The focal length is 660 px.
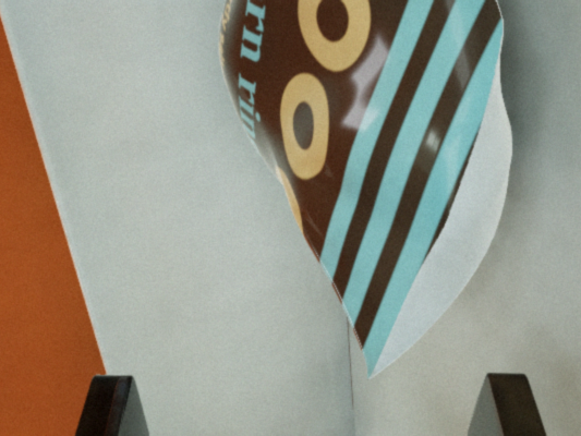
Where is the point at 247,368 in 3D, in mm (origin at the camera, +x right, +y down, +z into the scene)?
(-18, 64, 283)

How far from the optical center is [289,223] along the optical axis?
0.261 metres

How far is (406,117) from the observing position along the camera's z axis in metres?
0.125

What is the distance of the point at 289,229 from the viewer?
0.861 ft

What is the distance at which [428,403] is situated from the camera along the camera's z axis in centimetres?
24.6

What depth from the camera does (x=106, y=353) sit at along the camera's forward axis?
0.819ft

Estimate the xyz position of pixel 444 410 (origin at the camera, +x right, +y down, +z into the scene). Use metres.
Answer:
(0.055, 0.069, 0.237)

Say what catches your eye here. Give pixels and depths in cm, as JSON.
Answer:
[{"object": "snack bag", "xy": [317, 86], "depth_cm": 14.5}]

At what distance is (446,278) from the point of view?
0.438ft

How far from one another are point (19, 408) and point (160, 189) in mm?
111

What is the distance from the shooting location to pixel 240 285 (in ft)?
0.864

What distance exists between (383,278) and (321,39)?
0.175 ft

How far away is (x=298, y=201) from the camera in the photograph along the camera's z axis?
14.6 cm

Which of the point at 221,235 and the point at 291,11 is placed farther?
the point at 221,235

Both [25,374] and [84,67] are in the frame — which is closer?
[84,67]

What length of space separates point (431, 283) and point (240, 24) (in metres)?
0.078

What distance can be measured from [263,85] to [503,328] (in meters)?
0.097

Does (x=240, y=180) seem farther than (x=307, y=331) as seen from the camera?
No
